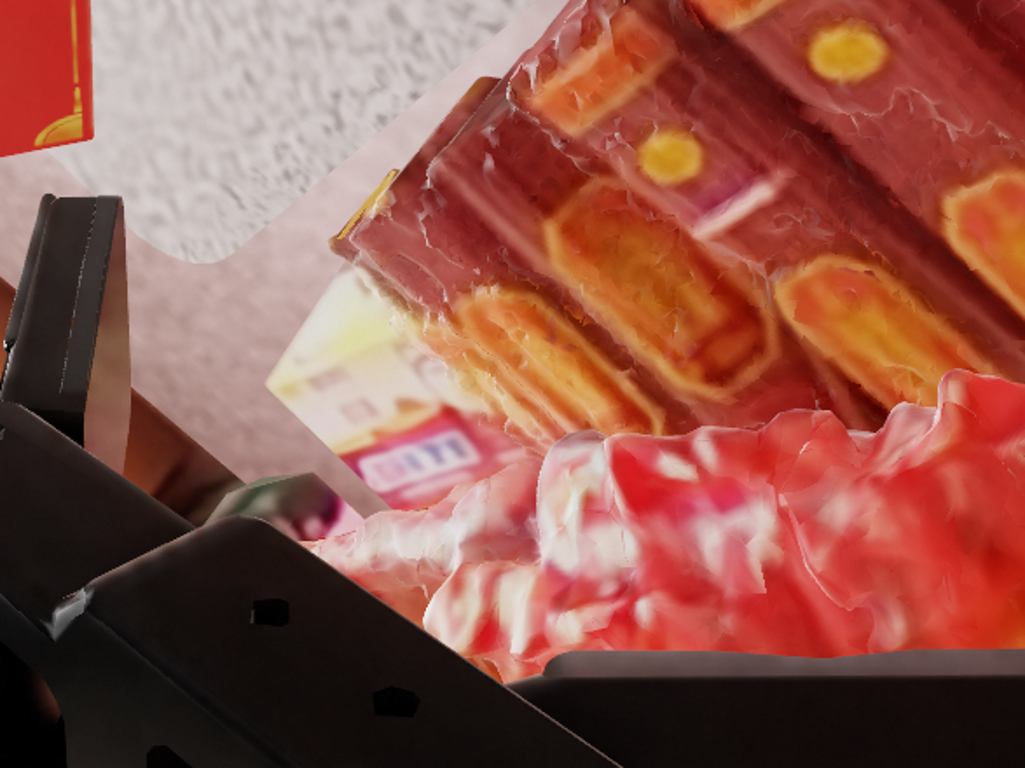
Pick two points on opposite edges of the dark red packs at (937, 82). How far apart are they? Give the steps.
Physical size ≈ 12.7 cm
Edges: (852, 160), (1009, 17)
Size in the image = √((1009 − 852)² + (160 − 17)²) = 212 px
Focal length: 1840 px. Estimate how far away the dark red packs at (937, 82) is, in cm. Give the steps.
Distance from the camera = focal length × physical size ÷ size in the image = 1840 × 12.7 ÷ 212 = 110.2 cm
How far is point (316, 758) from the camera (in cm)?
8.3
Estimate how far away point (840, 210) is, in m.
1.112
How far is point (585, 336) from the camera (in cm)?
129.6
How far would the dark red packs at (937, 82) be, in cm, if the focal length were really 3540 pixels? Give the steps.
Distance from the camera = focal length × physical size ÷ size in the image = 3540 × 12.7 ÷ 212 = 212.1 cm
